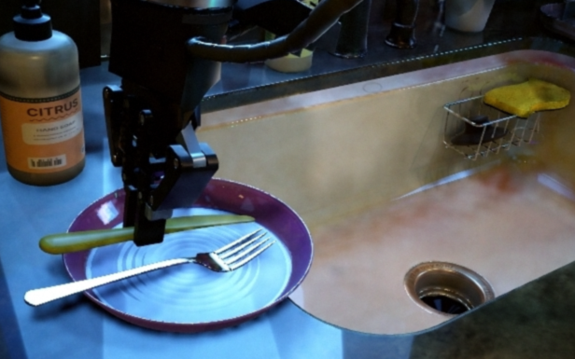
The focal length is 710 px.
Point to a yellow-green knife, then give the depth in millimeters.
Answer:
(101, 236), 500 millimeters

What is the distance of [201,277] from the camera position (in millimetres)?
522

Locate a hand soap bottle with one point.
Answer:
(36,108)

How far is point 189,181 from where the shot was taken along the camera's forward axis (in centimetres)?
45.0

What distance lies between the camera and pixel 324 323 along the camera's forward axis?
0.498 metres

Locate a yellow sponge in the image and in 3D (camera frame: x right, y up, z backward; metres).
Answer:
(511,101), at (0.321, 0.113, -1.020)

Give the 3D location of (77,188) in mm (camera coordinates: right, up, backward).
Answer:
(-183, -8, -619)

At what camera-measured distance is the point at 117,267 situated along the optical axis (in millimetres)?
526

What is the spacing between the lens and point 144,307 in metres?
0.491

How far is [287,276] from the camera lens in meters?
0.534

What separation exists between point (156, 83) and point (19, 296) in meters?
0.186

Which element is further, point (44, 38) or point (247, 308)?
point (44, 38)

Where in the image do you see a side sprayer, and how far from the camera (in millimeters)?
(405, 2), 970 millimeters

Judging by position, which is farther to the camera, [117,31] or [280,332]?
[280,332]

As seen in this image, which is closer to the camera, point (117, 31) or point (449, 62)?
point (117, 31)

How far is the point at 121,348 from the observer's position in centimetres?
46.1

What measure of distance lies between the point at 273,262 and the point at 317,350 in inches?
3.69

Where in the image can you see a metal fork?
(49, 296)

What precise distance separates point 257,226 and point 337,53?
16.70 inches

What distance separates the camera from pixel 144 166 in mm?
474

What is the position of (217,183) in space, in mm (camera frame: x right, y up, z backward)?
(-59, -3, -606)

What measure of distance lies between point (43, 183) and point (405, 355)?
1.106ft
